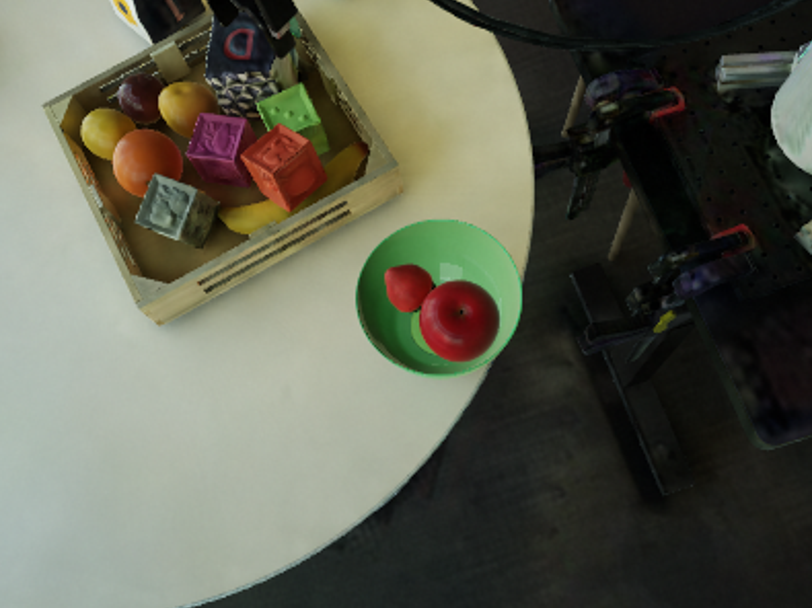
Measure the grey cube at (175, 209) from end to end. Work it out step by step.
Actual size ≈ 7.6 cm
Opposite edges: (144, 197), (213, 225)
Size in pixels = √((213 - 144)² + (225 - 197)²) = 74 px
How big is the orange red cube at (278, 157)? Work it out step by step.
Actual size ≈ 7.3 cm
Opposite edges: (262, 137), (309, 195)
Size in pixels = √((309 - 262)² + (195 - 137)²) = 75 px
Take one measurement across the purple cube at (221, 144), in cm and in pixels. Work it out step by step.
Actual size ≈ 7.4 cm
Opposite edges: (217, 182), (226, 115)
Size in pixels = √((226 - 217)² + (182 - 115)²) = 68 px
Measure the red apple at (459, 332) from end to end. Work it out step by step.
Actual size ≈ 7.5 cm
Opposite edges: (459, 279), (459, 361)
Size in pixels = 361 - 279 = 82 px
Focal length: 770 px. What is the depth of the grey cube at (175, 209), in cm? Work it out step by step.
Distance from the camera = focal length × actual size / size in pixels = 770 × 7.6 / 74 = 79.1 cm
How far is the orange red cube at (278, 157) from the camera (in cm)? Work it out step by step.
Distance from the camera = focal length × actual size / size in pixels = 770 × 7.3 / 75 = 74.9 cm
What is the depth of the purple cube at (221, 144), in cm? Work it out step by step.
Distance from the camera = focal length × actual size / size in pixels = 770 × 7.4 / 68 = 83.8 cm
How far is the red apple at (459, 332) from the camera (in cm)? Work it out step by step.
Distance from the camera = focal length × actual size / size in pixels = 770 × 7.5 / 82 = 70.4 cm
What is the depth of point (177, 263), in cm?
83.1
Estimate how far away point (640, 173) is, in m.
0.843
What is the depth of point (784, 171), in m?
0.813
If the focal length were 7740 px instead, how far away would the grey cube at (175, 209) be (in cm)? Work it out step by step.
Distance from the camera = focal length × actual size / size in pixels = 7740 × 7.6 / 74 = 794.9 cm
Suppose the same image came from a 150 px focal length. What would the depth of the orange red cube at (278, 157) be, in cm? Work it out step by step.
Distance from the camera = focal length × actual size / size in pixels = 150 × 7.3 / 75 = 14.6 cm
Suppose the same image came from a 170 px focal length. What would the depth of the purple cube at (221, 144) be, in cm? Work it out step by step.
Distance from the camera = focal length × actual size / size in pixels = 170 × 7.4 / 68 = 18.5 cm
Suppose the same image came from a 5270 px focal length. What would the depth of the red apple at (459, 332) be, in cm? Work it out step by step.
Distance from the camera = focal length × actual size / size in pixels = 5270 × 7.5 / 82 = 482.0 cm
